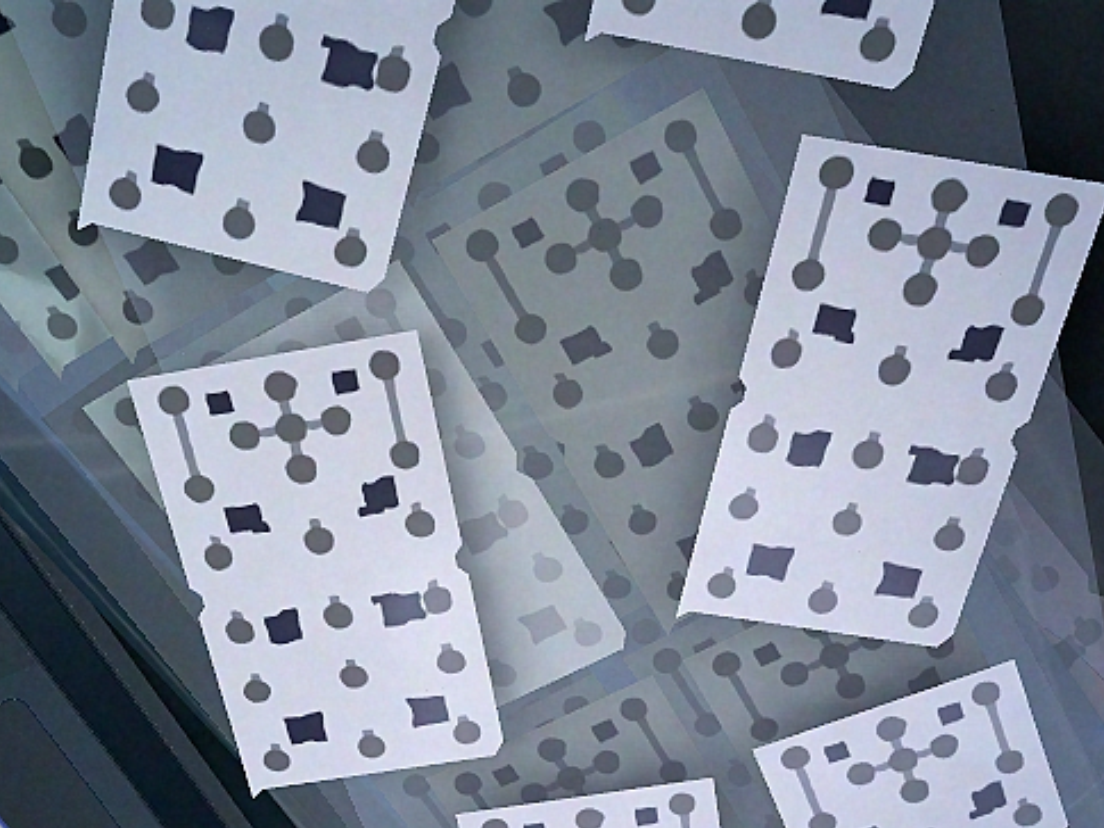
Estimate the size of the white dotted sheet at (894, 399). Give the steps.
Actual size ≈ 7.6 cm
Opposite edges: (833, 632), (957, 159)
Size in pixels = sqrt((957 - 833)^2 + (632 - 159)^2) = 489 px
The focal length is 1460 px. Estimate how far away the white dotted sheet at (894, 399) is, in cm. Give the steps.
Distance = focal length * actual size / size in pixels = 1460 * 7.6 / 489 = 22.7 cm
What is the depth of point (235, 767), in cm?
26.8
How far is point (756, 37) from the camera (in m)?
0.195
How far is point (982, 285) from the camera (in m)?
0.209
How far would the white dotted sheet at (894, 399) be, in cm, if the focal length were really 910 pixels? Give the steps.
Distance = focal length * actual size / size in pixels = 910 * 7.6 / 489 = 14.1 cm
